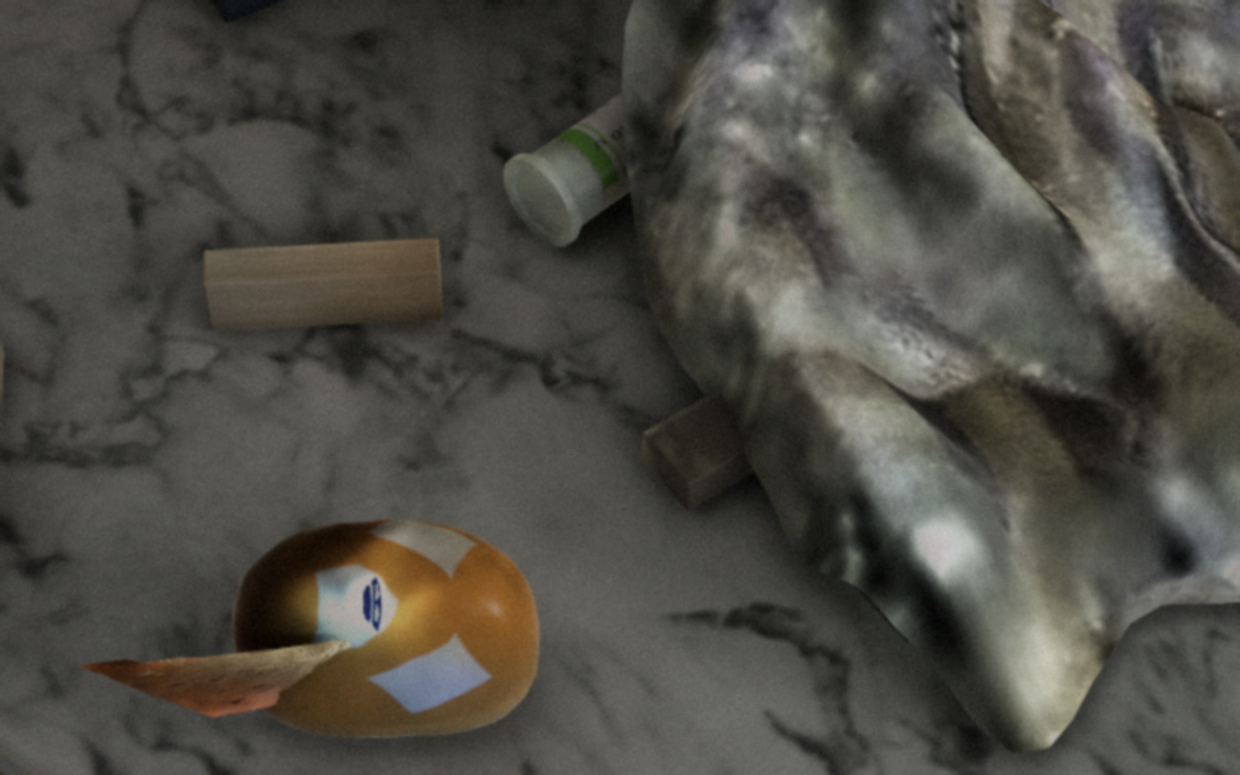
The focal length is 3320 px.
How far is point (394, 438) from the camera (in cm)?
106.1
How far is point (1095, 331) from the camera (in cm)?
104.3
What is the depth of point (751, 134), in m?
1.058
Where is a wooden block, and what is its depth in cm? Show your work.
Pixel: (717, 457)
Edges: (657, 476), (739, 429)
Span in pixels = sqrt((739 - 657)^2 + (476 - 429)^2) = 95 px
Actual span ≈ 3.0 cm
Depth = focal length * actual span / span in pixels = 3320 * 3.0 / 95 = 104.8 cm
